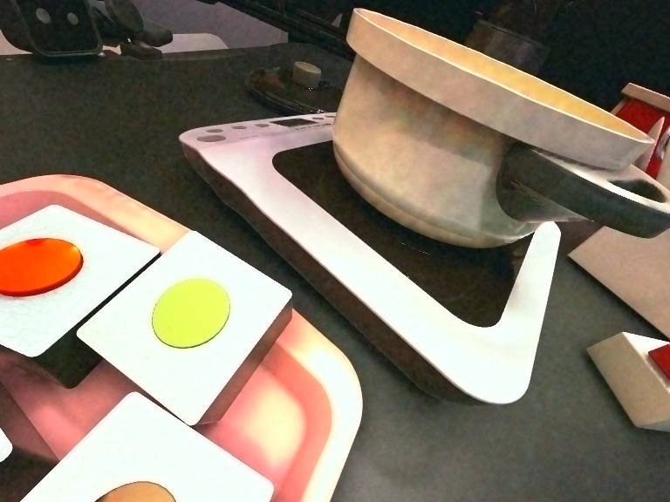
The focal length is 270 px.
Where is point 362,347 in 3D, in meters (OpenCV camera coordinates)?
(0.011, 0.039, 0.109)

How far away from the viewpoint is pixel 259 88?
0.785 feet

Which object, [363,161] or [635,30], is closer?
[363,161]

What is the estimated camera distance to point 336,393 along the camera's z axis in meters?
0.08

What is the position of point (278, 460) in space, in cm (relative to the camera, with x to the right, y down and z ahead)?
(-1.6, 5.8, 7.5)

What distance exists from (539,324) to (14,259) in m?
0.16

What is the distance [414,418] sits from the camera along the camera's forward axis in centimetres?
9.6

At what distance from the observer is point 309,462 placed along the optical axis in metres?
0.07

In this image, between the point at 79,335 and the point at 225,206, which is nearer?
the point at 79,335

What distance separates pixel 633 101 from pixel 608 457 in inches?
13.56

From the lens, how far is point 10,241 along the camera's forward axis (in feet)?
0.24

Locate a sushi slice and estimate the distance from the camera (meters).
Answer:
[194,348], 0.065 meters

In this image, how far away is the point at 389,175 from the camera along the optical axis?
0.09 meters

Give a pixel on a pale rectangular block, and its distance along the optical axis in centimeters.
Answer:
[635, 363], 12.4 centimeters

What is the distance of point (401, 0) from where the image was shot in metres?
0.56

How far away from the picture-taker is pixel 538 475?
9.5cm

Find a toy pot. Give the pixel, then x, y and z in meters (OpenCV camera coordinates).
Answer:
(407, 102), at (0.021, -0.044, 0.080)

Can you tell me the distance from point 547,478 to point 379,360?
0.226 ft

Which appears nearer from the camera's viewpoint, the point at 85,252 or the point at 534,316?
the point at 85,252

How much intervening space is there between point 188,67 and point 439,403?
0.32 m
